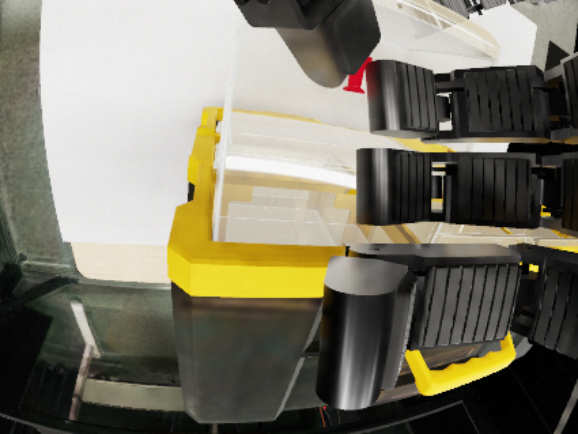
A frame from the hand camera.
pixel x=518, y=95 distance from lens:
0.076 m
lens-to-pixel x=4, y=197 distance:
1.023 m
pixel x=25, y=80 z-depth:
0.819 m
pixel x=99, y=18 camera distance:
0.276 m
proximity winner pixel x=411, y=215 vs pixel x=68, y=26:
Pixel x=411, y=215
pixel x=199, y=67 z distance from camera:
0.341 m
